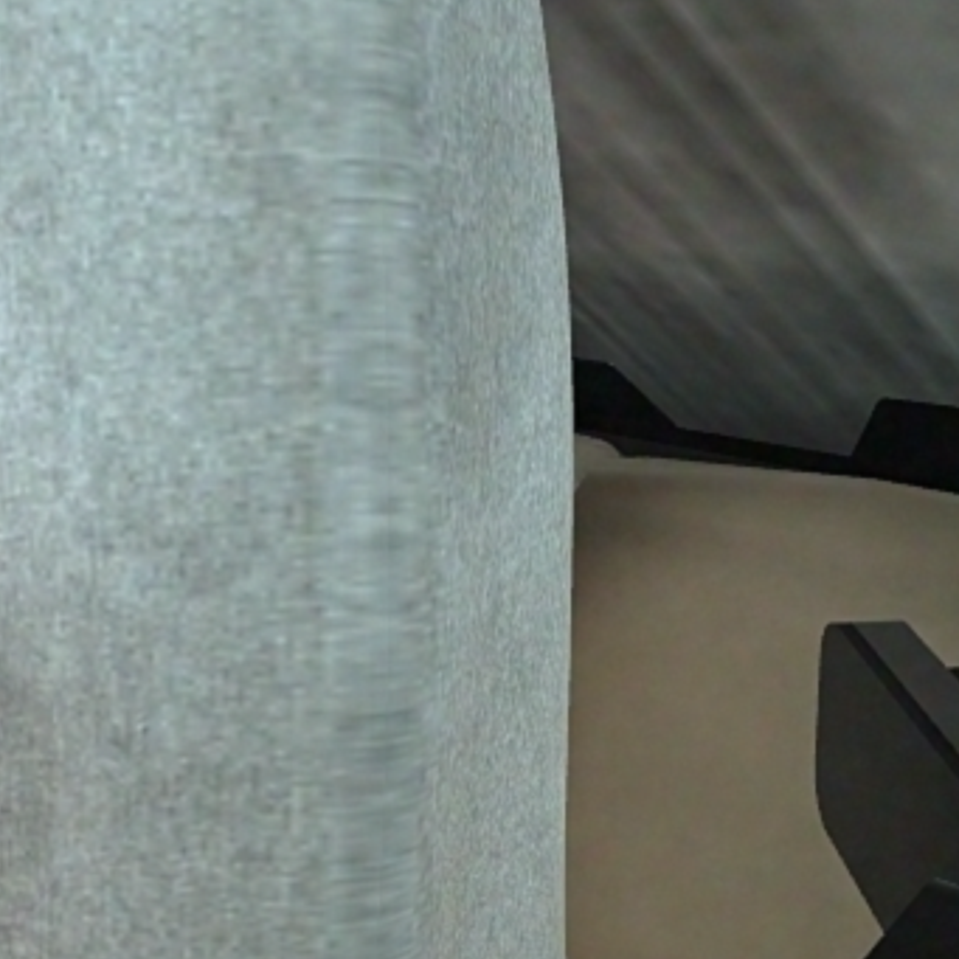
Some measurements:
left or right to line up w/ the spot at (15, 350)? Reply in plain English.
The side of the gripper that the spot at (15, 350) is on is the left.

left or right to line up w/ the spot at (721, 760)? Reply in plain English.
The side of the gripper that the spot at (721, 760) is on is the right.

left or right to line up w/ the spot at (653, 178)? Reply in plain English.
The side of the gripper that the spot at (653, 178) is on is the right.

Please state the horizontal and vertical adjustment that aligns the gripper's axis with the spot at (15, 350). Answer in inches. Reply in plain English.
The sideways and vertical offset from the gripper's axis to the spot at (15, 350) is 1.7in to the left and 1.2in up.

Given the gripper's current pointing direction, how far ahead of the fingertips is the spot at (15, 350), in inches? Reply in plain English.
Counting only the direction the gripper points, the spot at (15, 350) is ahead of the jaw tips by 1.1in.

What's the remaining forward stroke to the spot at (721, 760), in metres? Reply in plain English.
For the fingertips to be even with the spot at (721, 760), the arm must advance 0.200m.

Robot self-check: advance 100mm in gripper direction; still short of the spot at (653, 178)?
Yes.

